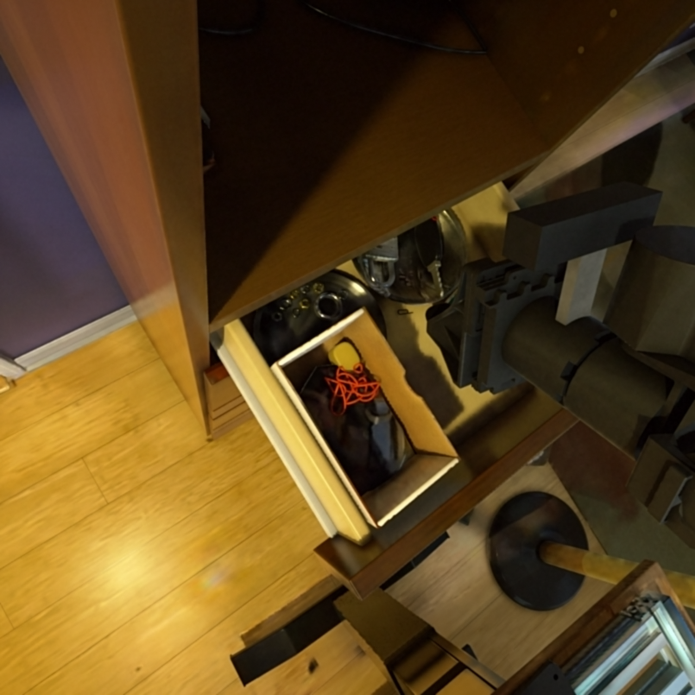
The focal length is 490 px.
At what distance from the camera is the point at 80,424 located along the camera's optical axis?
1.28 m

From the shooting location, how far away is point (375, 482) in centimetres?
42.0

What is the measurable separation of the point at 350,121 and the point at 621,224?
21.8cm

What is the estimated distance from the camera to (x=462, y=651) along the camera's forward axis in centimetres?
73.2

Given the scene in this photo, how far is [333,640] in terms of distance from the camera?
1.32 meters

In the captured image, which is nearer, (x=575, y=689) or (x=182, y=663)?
(x=575, y=689)

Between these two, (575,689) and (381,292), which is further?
(575,689)

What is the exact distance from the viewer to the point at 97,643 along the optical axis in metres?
1.18

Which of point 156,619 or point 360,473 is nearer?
point 360,473

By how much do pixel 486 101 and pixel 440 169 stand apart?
0.295ft

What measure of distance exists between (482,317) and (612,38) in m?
0.22

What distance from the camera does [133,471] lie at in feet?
4.22

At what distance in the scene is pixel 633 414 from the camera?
0.25m

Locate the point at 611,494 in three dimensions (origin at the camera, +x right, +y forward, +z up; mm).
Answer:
(877, 1623, -487)

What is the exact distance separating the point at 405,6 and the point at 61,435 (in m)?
1.26

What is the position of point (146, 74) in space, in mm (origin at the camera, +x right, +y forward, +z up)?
(-44, 106, 59)

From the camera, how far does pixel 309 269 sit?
0.35 m
